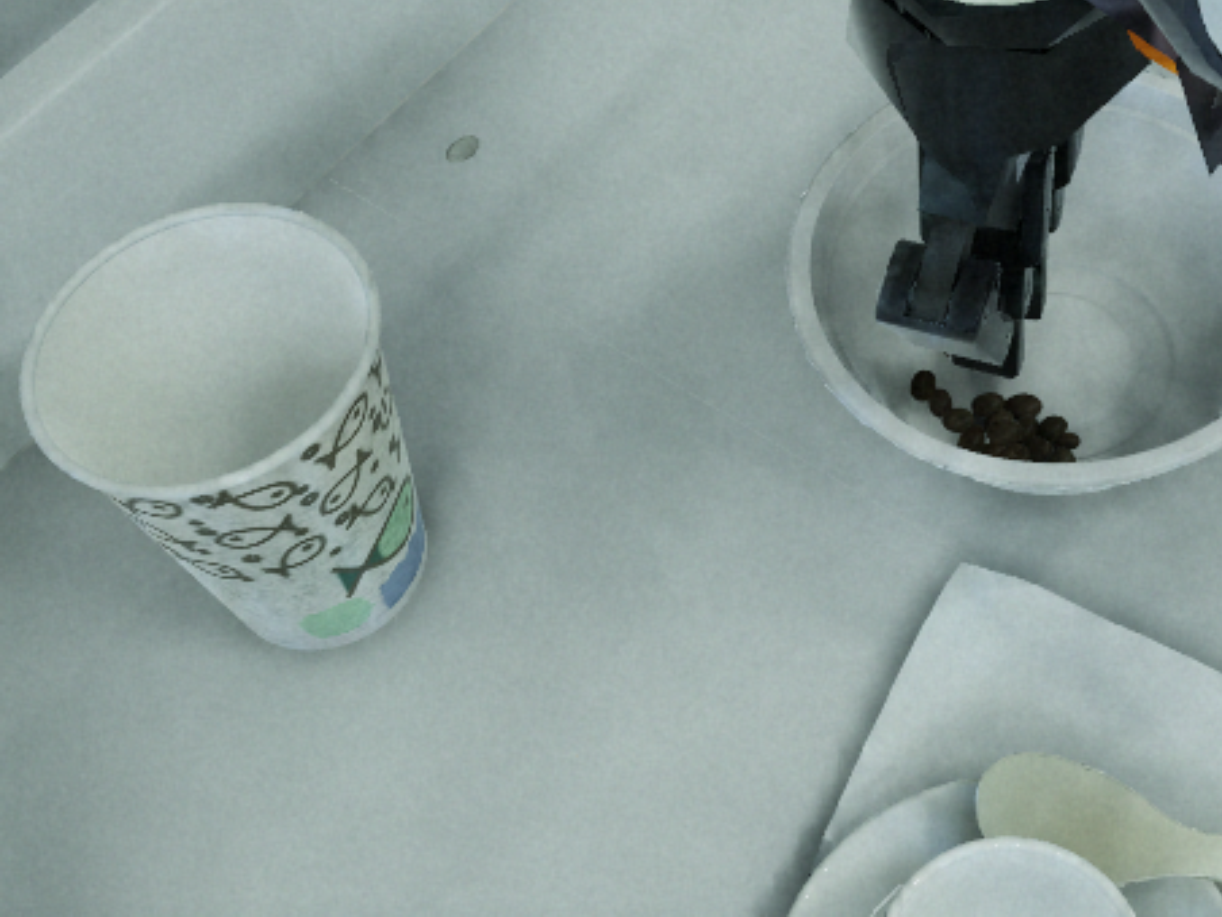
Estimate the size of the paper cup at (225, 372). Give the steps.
Physical size: about 12.2 cm
Opposite edges: (89, 258), (426, 541)
Apparent size = sqrt((426 - 89)^2 + (541 - 258)^2) = 440 px
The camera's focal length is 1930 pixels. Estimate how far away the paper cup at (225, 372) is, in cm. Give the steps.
Distance = focal length * physical size / apparent size = 1930 * 12.2 / 440 = 53.5 cm
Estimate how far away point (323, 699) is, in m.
0.546
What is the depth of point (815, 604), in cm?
55.4
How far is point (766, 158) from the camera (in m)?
0.650
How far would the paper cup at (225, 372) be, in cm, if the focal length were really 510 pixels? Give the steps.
Distance = focal length * physical size / apparent size = 510 * 12.2 / 440 = 14.1 cm
